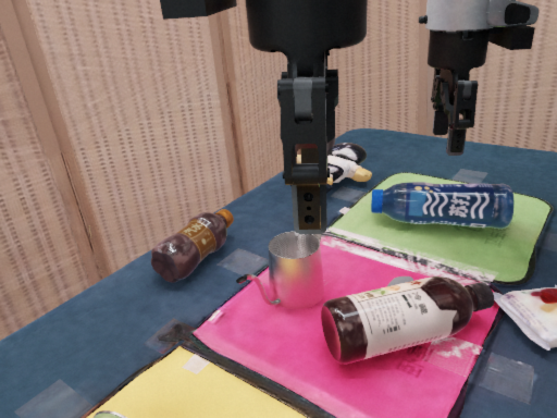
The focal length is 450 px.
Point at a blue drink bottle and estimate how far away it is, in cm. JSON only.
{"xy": [398, 205], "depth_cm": 70.8}
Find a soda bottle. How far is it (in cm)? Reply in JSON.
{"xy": [195, 242], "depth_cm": 64.2}
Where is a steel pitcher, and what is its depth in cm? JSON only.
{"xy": [289, 266], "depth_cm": 54.0}
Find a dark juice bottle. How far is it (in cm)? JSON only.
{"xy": [422, 303], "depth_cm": 46.9}
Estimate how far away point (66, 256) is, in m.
1.096
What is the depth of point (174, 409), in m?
0.447
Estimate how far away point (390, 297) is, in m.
0.472
